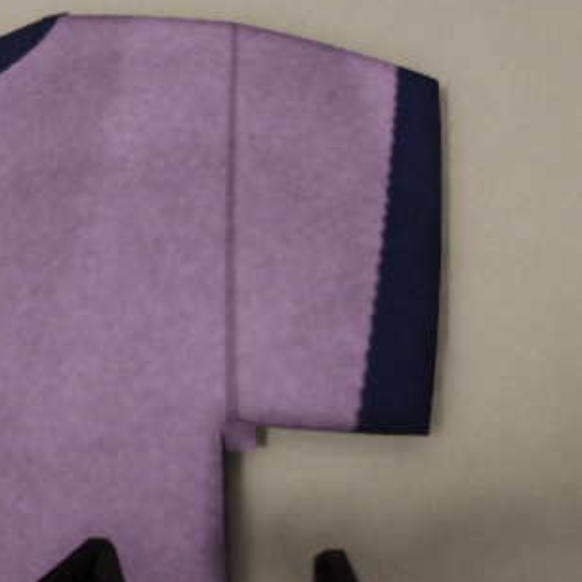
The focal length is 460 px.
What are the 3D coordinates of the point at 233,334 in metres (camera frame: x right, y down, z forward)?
(-0.014, 0.010, 0.109)

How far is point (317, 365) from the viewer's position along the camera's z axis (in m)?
0.11

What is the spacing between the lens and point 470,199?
125 mm

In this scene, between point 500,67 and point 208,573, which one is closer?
point 208,573

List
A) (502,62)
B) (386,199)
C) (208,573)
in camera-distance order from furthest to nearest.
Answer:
(502,62), (386,199), (208,573)

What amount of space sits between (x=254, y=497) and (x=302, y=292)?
0.170 feet

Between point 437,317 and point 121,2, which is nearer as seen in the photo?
point 437,317

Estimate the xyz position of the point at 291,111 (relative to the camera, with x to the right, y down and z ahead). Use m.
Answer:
(0.000, -0.051, 0.124)

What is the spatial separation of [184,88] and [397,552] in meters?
0.14

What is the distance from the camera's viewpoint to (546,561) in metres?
0.10

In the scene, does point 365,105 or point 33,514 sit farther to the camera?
point 365,105

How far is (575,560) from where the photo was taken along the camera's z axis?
0.327ft

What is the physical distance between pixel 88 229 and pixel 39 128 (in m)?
0.04

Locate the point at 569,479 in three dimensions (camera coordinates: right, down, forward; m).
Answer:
(0.079, 0.053, 0.106)

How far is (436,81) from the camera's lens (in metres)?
0.13

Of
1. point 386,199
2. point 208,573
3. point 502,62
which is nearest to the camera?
point 208,573

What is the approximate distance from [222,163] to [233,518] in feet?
0.30

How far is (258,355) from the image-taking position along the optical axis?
108 millimetres

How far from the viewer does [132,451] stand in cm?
10.1

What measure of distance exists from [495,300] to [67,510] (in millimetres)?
125

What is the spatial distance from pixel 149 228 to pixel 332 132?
0.06m

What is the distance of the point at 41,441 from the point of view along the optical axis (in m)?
0.10

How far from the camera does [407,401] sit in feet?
0.35
